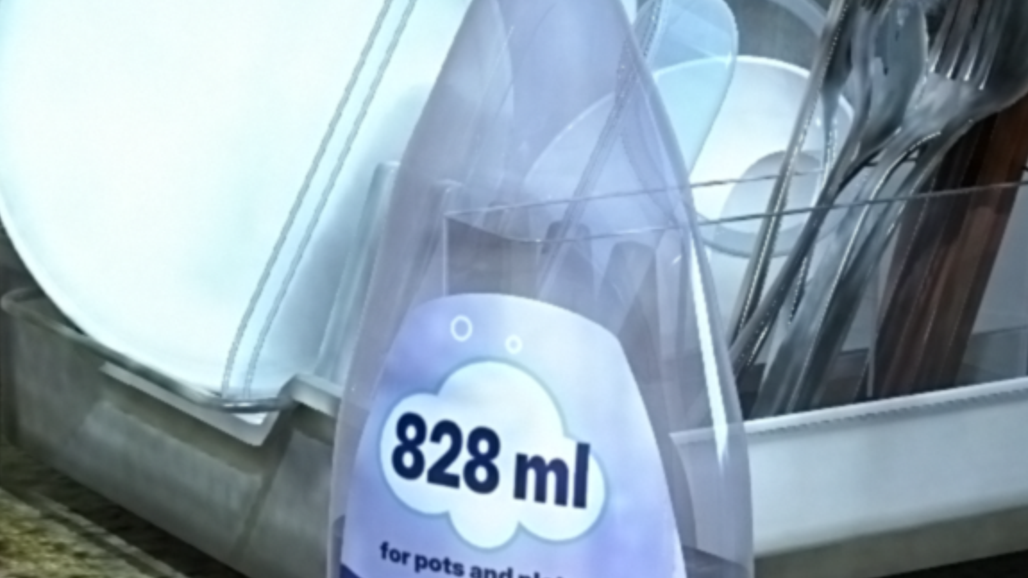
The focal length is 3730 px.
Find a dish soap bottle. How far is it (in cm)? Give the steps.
Pixel: (581, 535)
Edge pixels: (341, 397), (738, 397)
Size in pixels = 738 - 341 = 397 px
True size ~ 10.4 cm
Distance = focal length * true size / size in pixels = 3730 * 10.4 / 397 = 97.7 cm
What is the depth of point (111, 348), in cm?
125.6
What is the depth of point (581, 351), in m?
0.909
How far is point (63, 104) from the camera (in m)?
1.263
